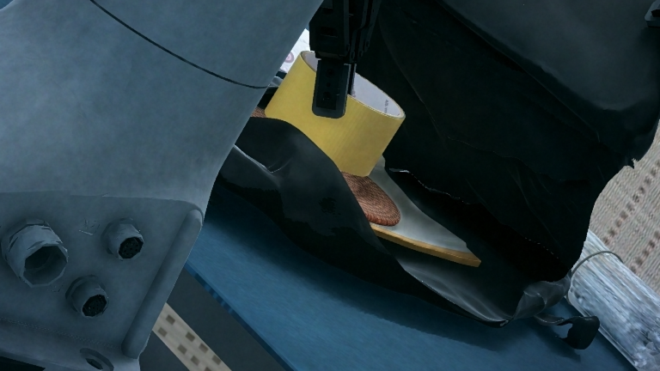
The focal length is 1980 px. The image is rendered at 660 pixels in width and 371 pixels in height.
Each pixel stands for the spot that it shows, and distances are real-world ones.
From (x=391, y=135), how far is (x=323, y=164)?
172 millimetres

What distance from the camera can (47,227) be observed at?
80.8cm

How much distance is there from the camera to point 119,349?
0.87 metres

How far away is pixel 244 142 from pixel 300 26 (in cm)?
38.7

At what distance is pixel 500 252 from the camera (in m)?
1.58

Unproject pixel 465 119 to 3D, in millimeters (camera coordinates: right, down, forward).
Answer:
(98, -47, 1426)

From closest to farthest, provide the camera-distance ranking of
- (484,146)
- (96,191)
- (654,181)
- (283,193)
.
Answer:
(96,191)
(283,193)
(484,146)
(654,181)

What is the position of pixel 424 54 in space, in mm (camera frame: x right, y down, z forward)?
(68, -94, 1424)

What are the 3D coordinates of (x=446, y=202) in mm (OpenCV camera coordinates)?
(95, 14, 1615)

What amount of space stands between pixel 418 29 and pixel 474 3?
0.166ft

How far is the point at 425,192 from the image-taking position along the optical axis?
161.7 centimetres

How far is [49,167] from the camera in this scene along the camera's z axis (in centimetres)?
80.7

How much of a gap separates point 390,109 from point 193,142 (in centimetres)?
57.0

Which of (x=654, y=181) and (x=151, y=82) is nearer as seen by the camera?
(x=151, y=82)

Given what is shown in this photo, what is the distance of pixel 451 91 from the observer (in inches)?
55.92

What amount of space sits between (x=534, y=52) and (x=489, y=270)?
0.702 ft

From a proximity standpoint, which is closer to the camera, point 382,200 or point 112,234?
point 112,234

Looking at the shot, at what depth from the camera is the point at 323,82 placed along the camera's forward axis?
1.33 m

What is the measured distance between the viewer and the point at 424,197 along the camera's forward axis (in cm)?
160.2

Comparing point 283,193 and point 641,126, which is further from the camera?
point 641,126

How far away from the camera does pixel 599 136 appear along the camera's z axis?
1.35 m

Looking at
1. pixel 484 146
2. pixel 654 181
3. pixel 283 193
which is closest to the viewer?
pixel 283 193

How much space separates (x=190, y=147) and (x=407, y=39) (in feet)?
1.97
